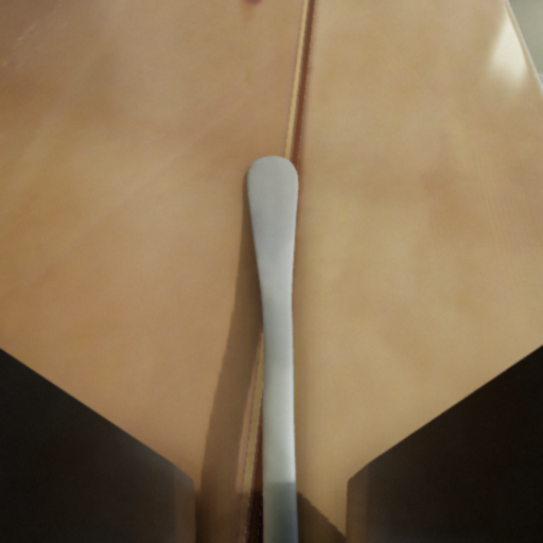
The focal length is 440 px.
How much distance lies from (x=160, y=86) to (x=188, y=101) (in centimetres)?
1.3

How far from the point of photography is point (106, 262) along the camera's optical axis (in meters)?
0.109

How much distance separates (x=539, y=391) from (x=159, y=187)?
11.4cm

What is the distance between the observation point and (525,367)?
0.025m

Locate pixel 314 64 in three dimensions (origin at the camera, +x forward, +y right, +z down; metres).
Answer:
(0.159, 0.015, -0.075)

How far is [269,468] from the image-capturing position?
0.073m

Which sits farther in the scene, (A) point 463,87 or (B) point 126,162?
(A) point 463,87

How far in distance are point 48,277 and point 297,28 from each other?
133 mm

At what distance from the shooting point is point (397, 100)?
14.7 cm

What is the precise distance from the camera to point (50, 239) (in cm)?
11.3

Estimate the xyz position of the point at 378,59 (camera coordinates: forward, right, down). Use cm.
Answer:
(16.1, 3.9, -7.7)

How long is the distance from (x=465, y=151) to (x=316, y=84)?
5.5cm

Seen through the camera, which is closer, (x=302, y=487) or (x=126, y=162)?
(x=302, y=487)

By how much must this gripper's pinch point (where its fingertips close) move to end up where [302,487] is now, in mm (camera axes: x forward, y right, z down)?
(7, 6, 0)

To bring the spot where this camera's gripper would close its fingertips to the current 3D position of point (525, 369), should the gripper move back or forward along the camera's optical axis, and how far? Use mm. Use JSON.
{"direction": "back", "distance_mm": 50}

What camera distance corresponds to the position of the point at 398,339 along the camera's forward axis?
0.323 ft

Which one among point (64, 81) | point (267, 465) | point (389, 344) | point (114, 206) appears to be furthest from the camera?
point (64, 81)

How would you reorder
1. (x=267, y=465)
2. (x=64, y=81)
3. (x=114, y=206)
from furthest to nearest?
(x=64, y=81) → (x=114, y=206) → (x=267, y=465)

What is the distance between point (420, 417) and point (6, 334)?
0.091 meters

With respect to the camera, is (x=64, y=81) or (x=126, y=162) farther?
(x=64, y=81)

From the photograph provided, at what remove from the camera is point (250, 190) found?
120mm

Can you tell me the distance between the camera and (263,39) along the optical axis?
16.7 cm

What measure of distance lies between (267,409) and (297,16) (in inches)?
6.35

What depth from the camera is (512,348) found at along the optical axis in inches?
3.85

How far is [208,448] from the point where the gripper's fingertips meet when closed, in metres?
0.017

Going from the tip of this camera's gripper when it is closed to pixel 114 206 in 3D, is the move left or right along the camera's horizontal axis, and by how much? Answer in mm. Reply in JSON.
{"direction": "left", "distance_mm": 43}

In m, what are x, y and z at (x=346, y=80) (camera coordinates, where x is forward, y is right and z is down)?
(0.153, 0.026, -0.067)
